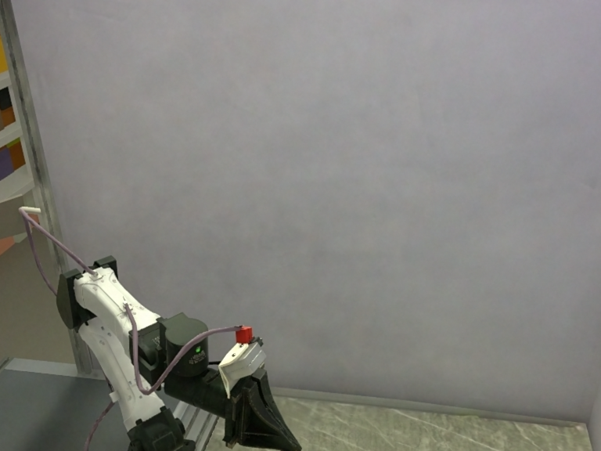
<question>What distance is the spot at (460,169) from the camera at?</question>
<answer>1147 millimetres</answer>
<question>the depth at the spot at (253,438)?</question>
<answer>942 millimetres</answer>
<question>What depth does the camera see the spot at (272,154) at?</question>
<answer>1206 millimetres</answer>
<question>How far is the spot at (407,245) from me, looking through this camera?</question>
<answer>1230 millimetres</answer>
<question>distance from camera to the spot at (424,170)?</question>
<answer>1161 millimetres</answer>
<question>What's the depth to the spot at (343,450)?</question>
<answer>1273 millimetres</answer>
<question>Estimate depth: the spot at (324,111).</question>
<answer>1152 millimetres</answer>
